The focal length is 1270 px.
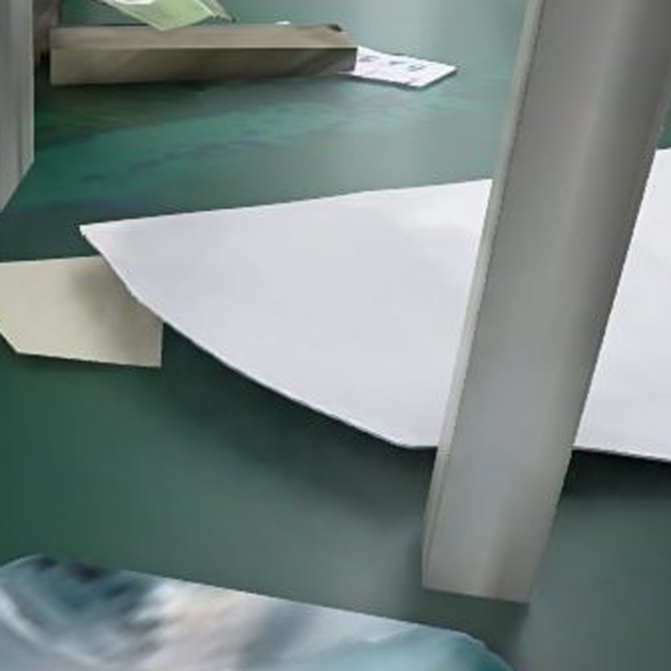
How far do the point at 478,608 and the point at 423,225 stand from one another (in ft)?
0.682

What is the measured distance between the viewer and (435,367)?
40.8cm

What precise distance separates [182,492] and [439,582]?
77 mm

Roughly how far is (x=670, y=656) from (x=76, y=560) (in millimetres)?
156

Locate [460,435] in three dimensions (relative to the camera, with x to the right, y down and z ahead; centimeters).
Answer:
(3.0, 2.4, 31.0)

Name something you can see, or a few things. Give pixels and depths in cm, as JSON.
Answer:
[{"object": "cream paper note", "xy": [108, 325], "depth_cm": 42.4}, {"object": "brown bar", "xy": [160, 50], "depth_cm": 60.1}, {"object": "small white label slip", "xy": [377, 60], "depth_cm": 66.0}]

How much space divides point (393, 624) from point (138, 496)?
3.23 inches

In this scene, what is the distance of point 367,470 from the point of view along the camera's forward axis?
37.8cm

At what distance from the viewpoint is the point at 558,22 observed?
0.254 metres

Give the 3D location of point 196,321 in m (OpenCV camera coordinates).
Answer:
(-0.044, -0.004, 0.399)

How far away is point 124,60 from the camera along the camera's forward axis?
23.51 inches

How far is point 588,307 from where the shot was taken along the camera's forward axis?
0.288 m

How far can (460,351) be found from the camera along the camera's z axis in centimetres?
32.1

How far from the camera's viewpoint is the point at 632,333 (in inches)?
18.05

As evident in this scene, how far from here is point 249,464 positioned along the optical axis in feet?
1.226
